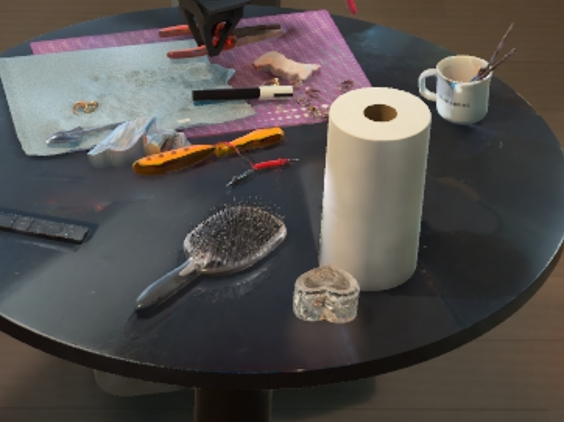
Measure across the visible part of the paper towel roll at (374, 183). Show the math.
Actual span: about 25.6 cm
Edge pixels: (367, 291), (382, 87)
Span in the image = sqrt((382 - 367)^2 + (291 - 87)^2) = 205 px
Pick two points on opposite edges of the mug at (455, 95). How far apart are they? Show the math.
Actual span: about 9.7 cm
Edge pixels: (455, 56), (455, 122)
Span in the image = 122 - 56 = 66 px
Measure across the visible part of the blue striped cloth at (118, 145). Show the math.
Actual span: about 12.5 cm
Edge pixels: (87, 155), (173, 129)
Span in the image = sqrt((173 - 87)^2 + (155 - 129)^2) = 90 px
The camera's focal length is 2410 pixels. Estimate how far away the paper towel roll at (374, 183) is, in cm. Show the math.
Depth = focal length * actual span / span in the image = 2410 * 25.6 / 205 = 301.0 cm
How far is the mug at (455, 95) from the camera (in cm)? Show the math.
Depth = focal length * actual span / span in the image = 2410 * 9.7 / 66 = 354.2 cm
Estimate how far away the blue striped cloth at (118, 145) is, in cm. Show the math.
Depth = focal length * actual span / span in the image = 2410 * 12.5 / 90 = 334.7 cm
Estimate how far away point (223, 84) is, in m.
3.42
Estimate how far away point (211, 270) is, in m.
3.02
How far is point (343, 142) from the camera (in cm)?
291.8
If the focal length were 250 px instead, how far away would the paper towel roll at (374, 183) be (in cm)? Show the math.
Depth = focal length * actual span / span in the image = 250 * 25.6 / 205 = 31.2 cm
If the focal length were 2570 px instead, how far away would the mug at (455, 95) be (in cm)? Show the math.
Depth = focal length * actual span / span in the image = 2570 * 9.7 / 66 = 377.7 cm
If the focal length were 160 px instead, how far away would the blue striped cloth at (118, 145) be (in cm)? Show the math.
Depth = focal length * actual span / span in the image = 160 * 12.5 / 90 = 22.2 cm
